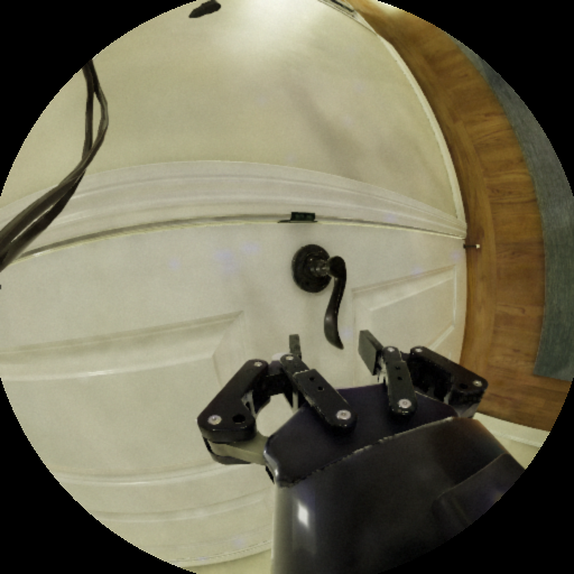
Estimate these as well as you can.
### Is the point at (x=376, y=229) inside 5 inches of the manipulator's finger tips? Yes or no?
no

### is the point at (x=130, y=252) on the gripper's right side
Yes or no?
no

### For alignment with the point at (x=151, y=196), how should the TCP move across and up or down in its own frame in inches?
left by 6.9 inches, up by 5.4 inches

